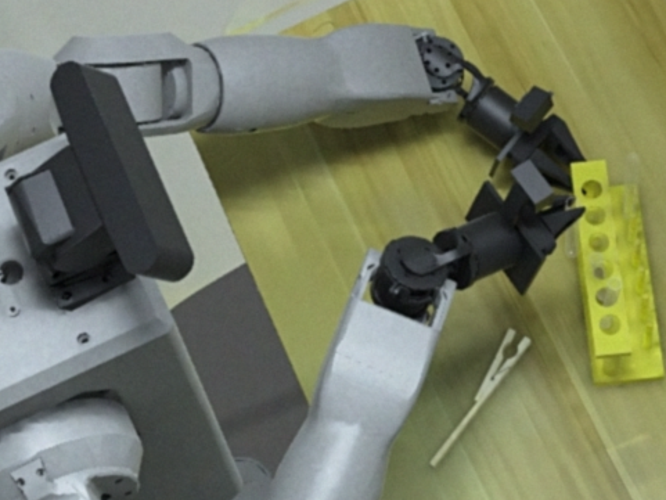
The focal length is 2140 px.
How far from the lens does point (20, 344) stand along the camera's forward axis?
1.551 metres

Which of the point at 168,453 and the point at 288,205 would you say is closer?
the point at 168,453

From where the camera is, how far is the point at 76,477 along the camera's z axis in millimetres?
1576

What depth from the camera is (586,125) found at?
2.479 meters

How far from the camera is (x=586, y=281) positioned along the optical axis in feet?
7.570

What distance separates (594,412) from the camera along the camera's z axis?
2344mm

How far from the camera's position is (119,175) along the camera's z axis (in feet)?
4.871

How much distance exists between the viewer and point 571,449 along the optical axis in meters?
2.330

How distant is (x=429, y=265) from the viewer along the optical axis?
204.4 cm

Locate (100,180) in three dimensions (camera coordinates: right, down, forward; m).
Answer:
(-0.162, -0.048, 1.493)

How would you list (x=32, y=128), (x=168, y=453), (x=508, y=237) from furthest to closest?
(x=508, y=237) → (x=32, y=128) → (x=168, y=453)

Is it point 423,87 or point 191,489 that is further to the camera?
point 423,87

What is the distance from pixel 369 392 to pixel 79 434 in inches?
18.72

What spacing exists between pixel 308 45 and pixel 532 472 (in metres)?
0.522

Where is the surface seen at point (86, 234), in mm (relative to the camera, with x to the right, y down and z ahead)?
(-172, -11, 1495)

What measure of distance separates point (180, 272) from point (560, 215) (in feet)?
2.390

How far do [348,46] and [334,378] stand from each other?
0.455 metres
